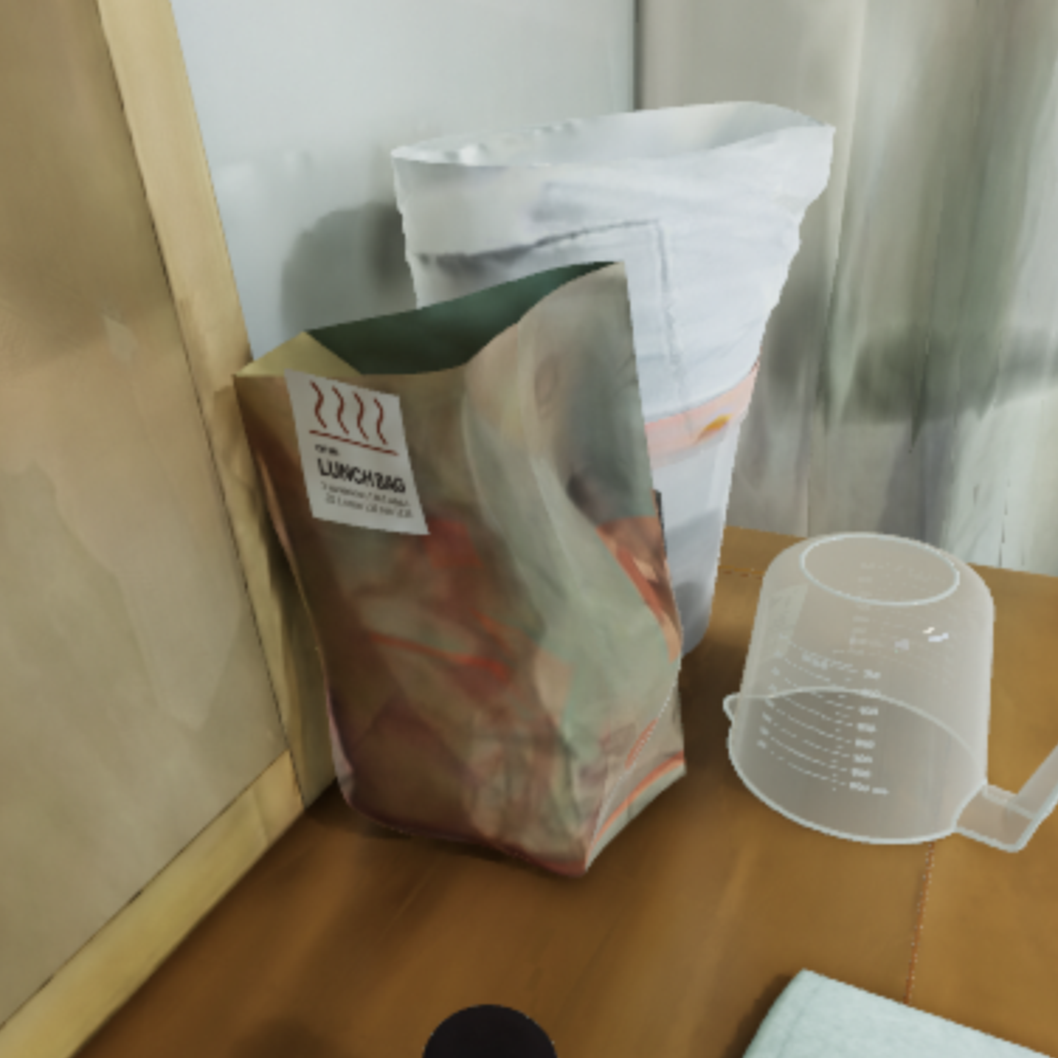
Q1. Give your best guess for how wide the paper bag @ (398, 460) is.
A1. It's about 184 millimetres across.

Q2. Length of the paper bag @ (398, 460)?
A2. 286 millimetres end to end.

